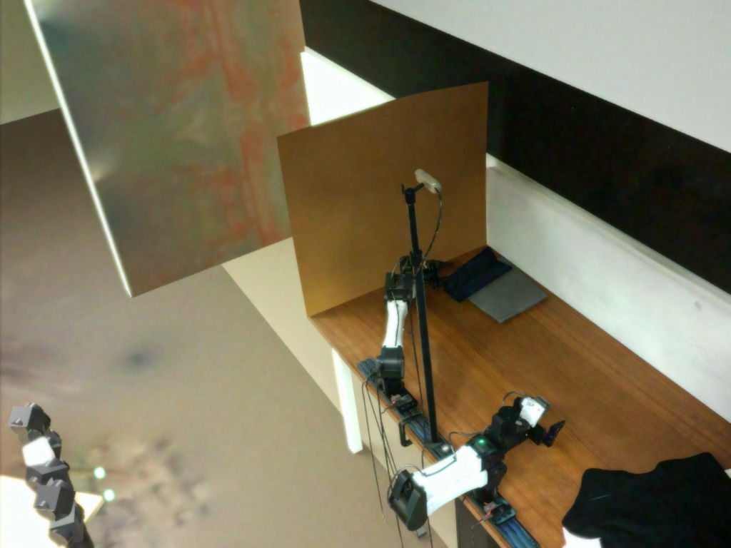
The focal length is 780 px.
the dark blue folded cloth @ (480,266) width - 0.12 metres
the grey folded cloth @ (512,290) z distance from camera - 2.92 metres
the dark blue folded cloth @ (480,266) depth value - 3.02 metres
